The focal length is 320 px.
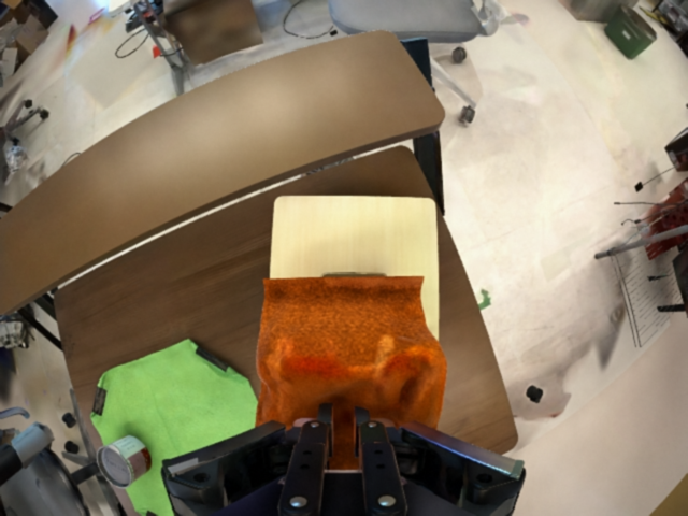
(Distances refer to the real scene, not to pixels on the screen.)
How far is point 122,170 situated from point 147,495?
466 millimetres

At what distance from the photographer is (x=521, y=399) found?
1.011 m

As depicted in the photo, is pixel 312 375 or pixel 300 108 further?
pixel 300 108

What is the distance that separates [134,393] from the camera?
357 mm

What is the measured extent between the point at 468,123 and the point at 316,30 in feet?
2.830

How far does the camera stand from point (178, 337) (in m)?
0.372

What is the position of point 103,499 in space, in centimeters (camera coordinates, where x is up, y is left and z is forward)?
(-118.2, 117.6, 91.7)

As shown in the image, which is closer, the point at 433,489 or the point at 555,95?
the point at 433,489

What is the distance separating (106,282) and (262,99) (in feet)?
1.151

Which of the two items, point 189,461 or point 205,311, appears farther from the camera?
point 205,311

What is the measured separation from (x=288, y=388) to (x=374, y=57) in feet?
1.047

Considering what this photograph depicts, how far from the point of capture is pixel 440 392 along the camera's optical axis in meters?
0.141

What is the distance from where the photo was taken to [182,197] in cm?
26.8

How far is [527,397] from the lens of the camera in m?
1.012

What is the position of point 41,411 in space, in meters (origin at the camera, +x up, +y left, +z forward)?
(-0.799, 1.577, 0.983)

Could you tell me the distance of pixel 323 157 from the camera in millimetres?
271

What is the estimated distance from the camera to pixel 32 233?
0.269m

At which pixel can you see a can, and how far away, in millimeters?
(138, 462), 307 millimeters
